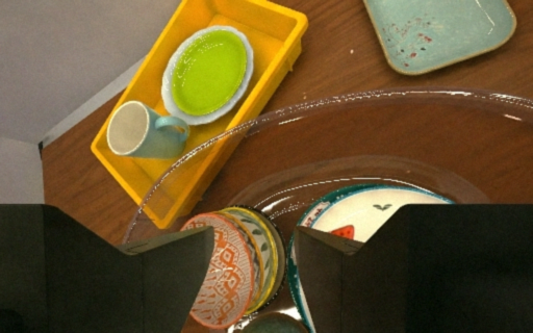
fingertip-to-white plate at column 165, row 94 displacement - left by 18 cm, up by 15 cm and forward by 32 cm
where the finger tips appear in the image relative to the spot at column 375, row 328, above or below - above
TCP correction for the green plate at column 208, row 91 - left by 9 cm and up by 15 cm
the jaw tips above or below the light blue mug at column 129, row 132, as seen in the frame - below
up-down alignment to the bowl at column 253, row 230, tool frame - down by 4 cm
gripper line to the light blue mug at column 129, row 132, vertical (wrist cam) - up by 8 cm
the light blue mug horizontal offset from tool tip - left by 22 cm
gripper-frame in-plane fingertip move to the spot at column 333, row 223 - right by 9 cm and down by 4 cm
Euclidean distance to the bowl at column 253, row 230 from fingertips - 15 cm
